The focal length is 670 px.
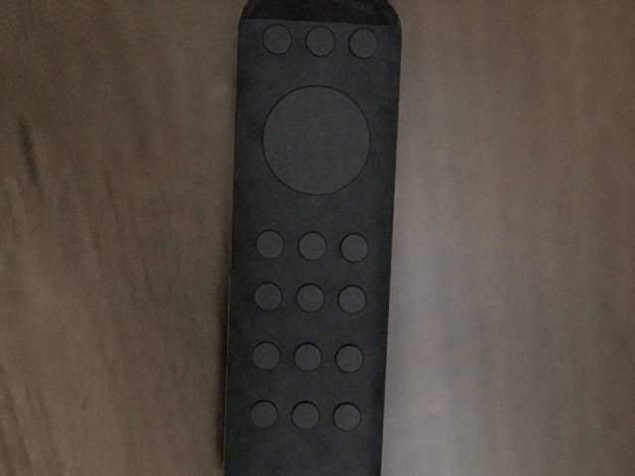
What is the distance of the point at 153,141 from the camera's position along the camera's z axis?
18.5cm

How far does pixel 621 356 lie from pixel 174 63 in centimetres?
15.0

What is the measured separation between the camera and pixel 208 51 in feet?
0.602

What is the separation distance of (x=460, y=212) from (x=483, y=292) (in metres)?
0.023

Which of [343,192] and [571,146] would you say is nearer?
[343,192]

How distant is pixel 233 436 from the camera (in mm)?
171

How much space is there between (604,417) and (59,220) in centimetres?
16.4

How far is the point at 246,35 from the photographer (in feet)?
0.539

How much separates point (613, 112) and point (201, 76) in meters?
0.114

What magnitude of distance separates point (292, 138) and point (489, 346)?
0.082 meters

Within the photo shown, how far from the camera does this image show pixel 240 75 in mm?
165

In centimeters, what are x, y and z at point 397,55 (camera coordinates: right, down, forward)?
(2.0, -4.5, 16.6)

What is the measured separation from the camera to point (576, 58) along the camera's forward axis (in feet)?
0.612

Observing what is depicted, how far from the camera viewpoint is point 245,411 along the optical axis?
170 mm

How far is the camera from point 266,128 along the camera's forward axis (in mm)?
164

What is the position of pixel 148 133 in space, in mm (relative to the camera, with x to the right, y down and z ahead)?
(-46, -29, 185)

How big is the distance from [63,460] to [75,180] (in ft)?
0.259

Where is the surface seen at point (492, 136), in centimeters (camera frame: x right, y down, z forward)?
(4.9, -2.8, 18.7)

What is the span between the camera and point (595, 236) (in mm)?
190
